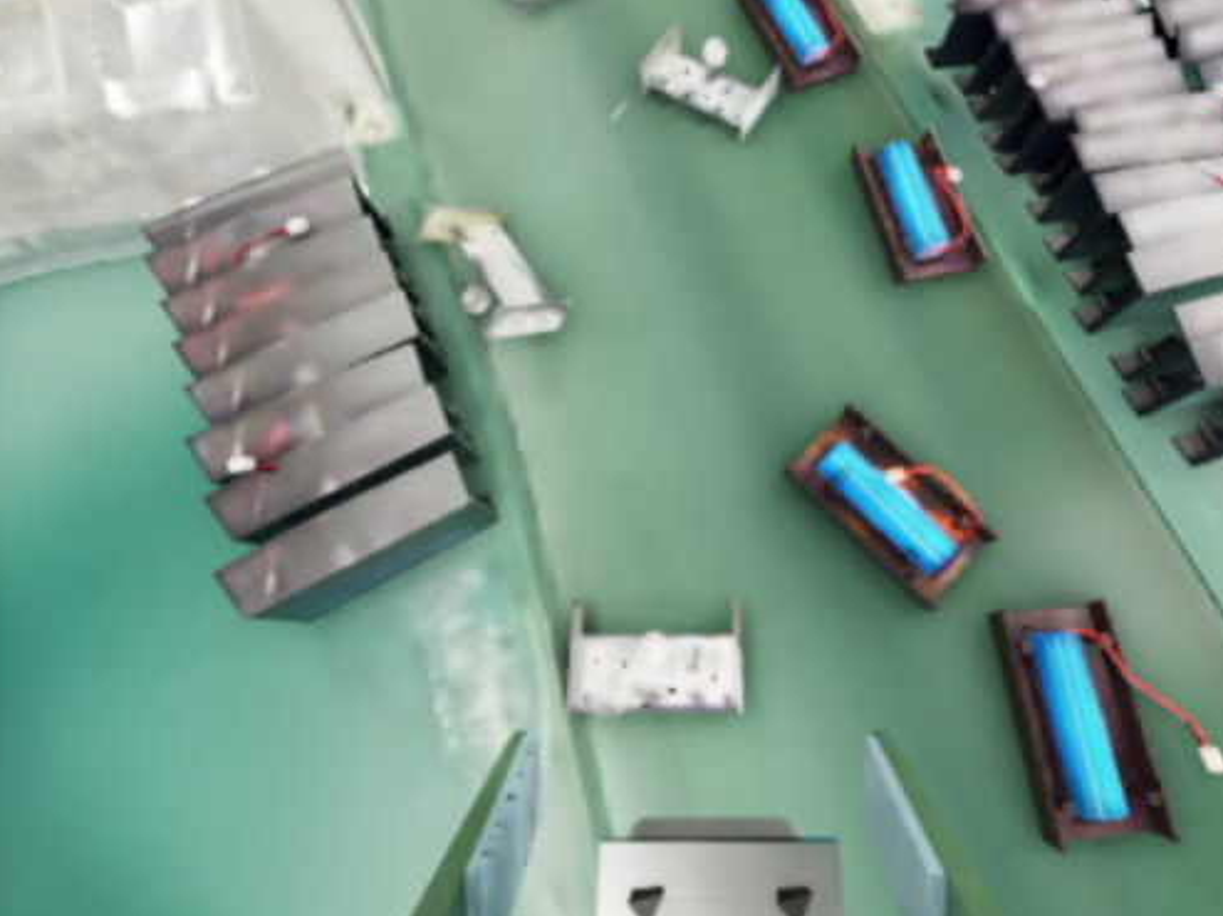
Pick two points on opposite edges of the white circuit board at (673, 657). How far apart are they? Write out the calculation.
Real size ≈ 7.0 cm
Edges: (570, 657), (739, 657)
Size in the image = 739 − 570 = 169 px
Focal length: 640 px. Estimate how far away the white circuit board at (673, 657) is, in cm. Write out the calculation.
Depth = focal length × real size / size in the image = 640 × 7.0 / 169 = 26.5 cm
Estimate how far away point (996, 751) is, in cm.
26.4
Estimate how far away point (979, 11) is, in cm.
35.3
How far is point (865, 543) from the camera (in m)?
0.279
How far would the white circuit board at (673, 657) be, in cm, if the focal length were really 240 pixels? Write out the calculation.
Depth = focal length × real size / size in the image = 240 × 7.0 / 169 = 9.9 cm
